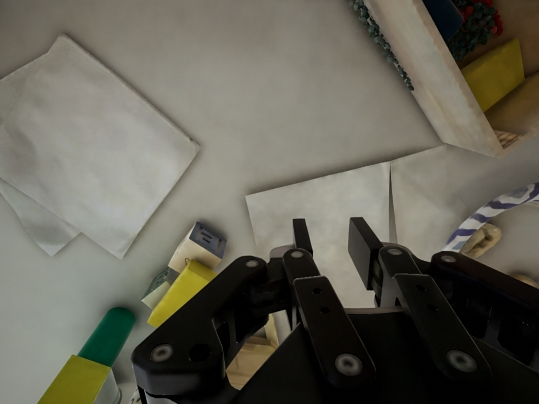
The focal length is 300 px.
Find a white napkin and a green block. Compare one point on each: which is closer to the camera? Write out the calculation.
White napkin: pixel (55, 147), depth ≈ 22.8 cm
Green block: pixel (113, 332), depth ≈ 25.6 cm
Compare the depths: 22.8 < 25.6
Closer: white napkin
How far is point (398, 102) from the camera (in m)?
0.224
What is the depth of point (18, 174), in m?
0.232
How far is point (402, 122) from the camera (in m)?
0.230
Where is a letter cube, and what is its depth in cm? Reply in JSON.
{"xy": [201, 239], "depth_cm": 23.6}
